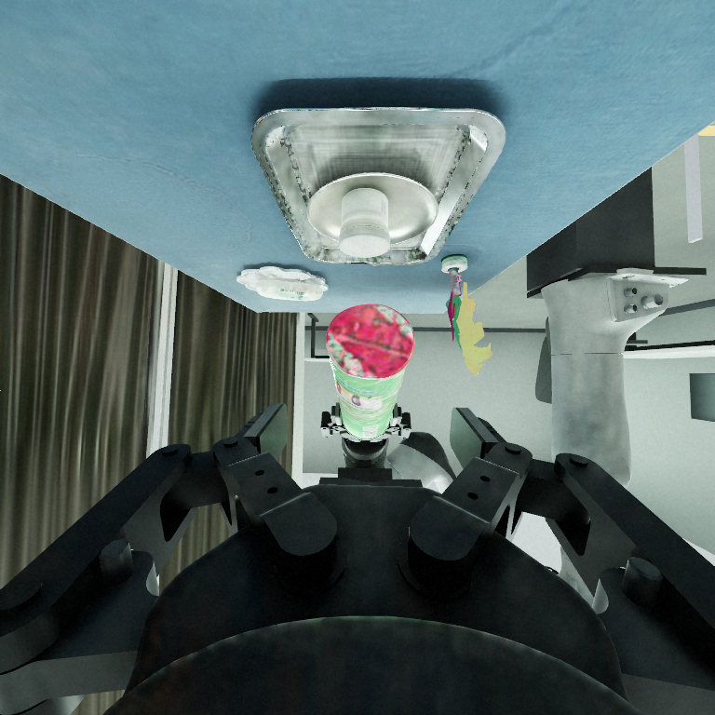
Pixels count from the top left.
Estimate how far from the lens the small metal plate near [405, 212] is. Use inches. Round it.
12
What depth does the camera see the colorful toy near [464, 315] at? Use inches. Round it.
17
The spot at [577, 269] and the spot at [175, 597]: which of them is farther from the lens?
spot at [577, 269]
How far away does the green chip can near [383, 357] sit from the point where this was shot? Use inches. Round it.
8
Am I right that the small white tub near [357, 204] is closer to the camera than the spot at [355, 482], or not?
no
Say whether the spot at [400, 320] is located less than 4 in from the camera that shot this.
no
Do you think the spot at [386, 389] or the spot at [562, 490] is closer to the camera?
spot at [562, 490]
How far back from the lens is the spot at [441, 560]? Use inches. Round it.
2
